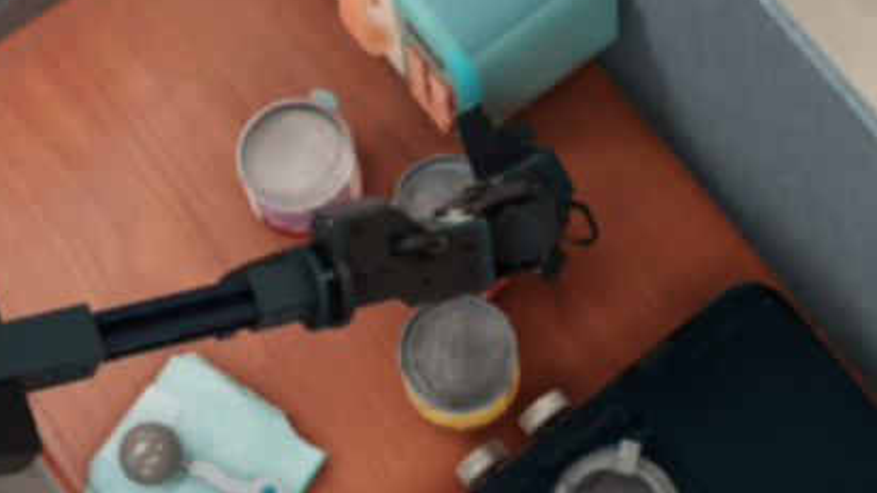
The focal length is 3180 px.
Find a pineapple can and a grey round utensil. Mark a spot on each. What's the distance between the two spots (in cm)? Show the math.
Pineapple can: at (468, 372), depth ≈ 171.3 cm
Grey round utensil: at (156, 455), depth ≈ 173.0 cm
Offset in the image plane ≈ 17.6 cm
Depth offset = 173.0 − 171.3 = 1.7 cm
Straight-line distance = √(offset in the image plane² + depth offset²) = √(17.6² + 1.7²) = 17.7 cm
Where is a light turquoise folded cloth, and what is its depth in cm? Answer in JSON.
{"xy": [248, 436], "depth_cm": 175.2}
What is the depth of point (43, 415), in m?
1.772
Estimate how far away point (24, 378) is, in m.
1.467
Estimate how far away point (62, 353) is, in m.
1.472
